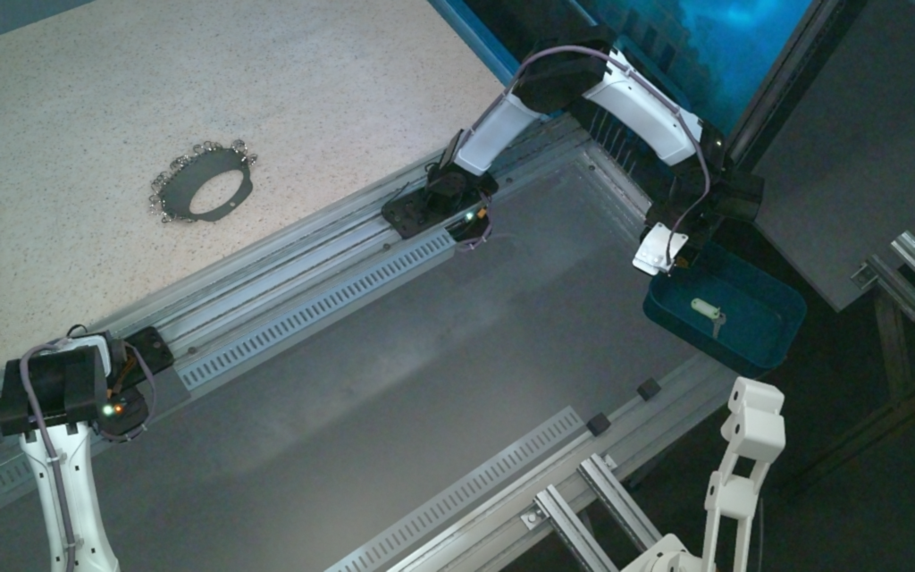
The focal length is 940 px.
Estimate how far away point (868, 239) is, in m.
1.69
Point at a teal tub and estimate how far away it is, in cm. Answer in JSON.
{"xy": [752, 330], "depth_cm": 155.8}
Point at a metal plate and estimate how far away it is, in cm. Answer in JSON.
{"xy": [229, 160], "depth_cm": 158.1}
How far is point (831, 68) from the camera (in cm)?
189.8
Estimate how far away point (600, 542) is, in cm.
213.3
